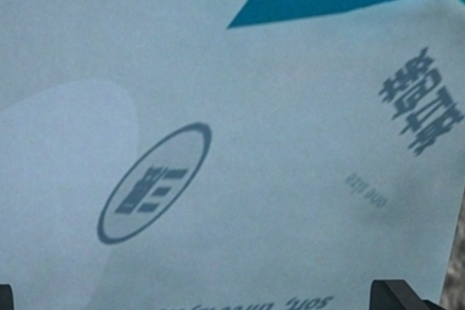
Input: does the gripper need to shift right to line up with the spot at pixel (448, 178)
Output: Yes.
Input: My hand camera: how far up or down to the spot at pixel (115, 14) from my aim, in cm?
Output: up by 7.2
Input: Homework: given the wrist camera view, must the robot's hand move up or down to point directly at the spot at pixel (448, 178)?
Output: up
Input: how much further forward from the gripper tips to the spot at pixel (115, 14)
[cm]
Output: 4.0
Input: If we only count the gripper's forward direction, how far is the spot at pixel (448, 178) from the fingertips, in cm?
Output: 5.1
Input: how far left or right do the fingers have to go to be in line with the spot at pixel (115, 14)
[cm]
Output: left by 2.2
